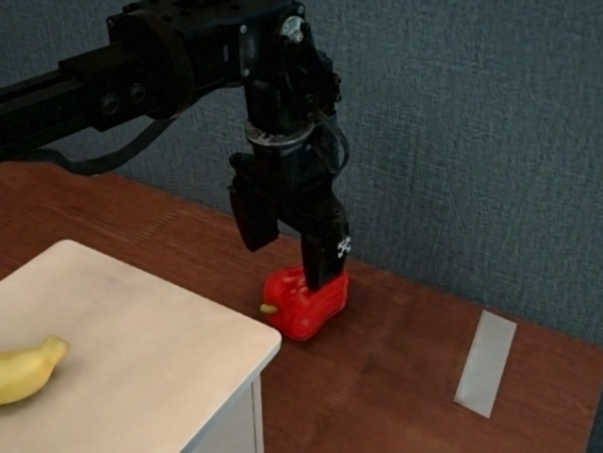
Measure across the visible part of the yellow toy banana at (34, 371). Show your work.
Physical size: about 1.9 cm
Edge pixels: (26, 348), (40, 388)
Size in the image = sqrt((40 - 26)^2 + (388 - 348)^2) = 42 px
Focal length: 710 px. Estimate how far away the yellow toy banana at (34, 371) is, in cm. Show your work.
Distance = focal length * physical size / size in the image = 710 * 1.9 / 42 = 32.1 cm
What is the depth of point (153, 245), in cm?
56.8
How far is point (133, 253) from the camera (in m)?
0.559
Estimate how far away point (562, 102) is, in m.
0.426
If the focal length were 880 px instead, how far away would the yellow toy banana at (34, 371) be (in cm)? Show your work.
Distance = focal length * physical size / size in the image = 880 * 1.9 / 42 = 39.8 cm
